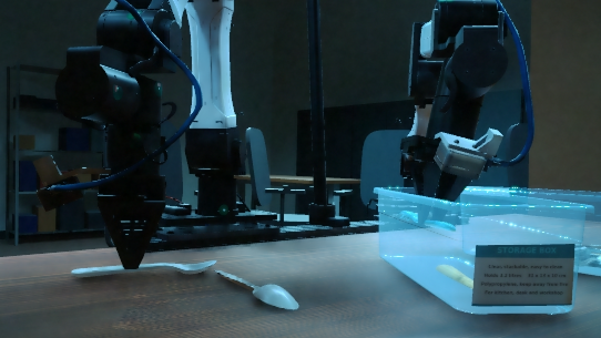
Relative to the camera, the white spoon at column 99, row 270 sits at a depth of 57.7 centimetres.
Measured from the camera, the spot at pixel column 205, row 9 is 77.5 centimetres away.
The clear plastic container at column 537, row 245 has a depth from the camera of 46.8 centimetres.
